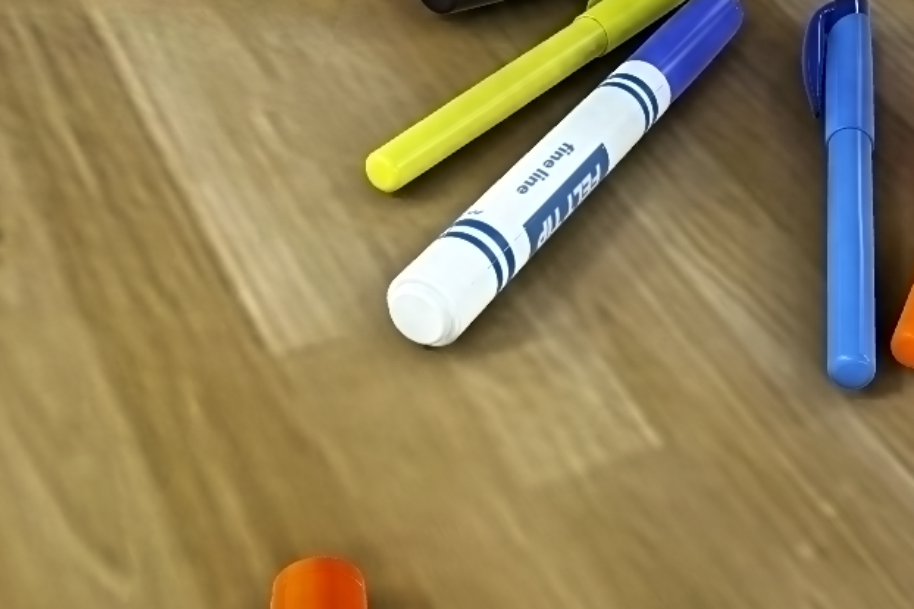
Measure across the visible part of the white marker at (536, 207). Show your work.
Actual size ≈ 1.4 cm
Edges: (504, 175), (557, 228)
Size in pixels = √((557 − 504)² + (228 − 175)²) = 75 px
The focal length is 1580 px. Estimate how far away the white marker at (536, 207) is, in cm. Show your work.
Distance = focal length × actual size / size in pixels = 1580 × 1.4 / 75 = 29.5 cm
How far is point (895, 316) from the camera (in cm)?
31.1
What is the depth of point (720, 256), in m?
0.316
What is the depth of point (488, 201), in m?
0.293
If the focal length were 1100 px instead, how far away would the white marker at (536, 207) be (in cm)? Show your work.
Distance = focal length × actual size / size in pixels = 1100 × 1.4 / 75 = 20.5 cm
